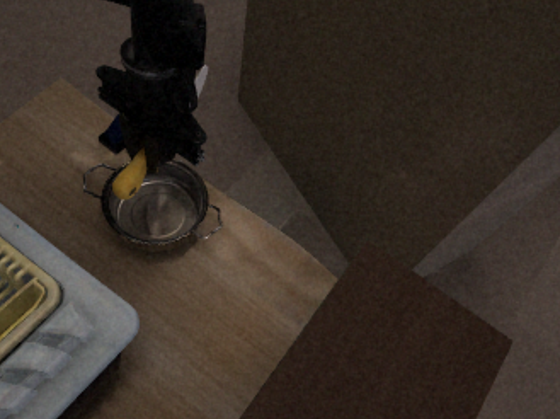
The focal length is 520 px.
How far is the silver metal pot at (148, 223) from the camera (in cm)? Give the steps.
Real span: about 10.2 cm
Opposite edges: (102, 210), (209, 198)
Span in the image = sqrt((209 - 102)^2 + (210 - 198)^2) = 108 px
Distance from the camera = focal length * real span / span in the image = 520 * 10.2 / 108 = 49.1 cm
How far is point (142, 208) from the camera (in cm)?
53.6
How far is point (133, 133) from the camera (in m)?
0.42
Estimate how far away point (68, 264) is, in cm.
41.3
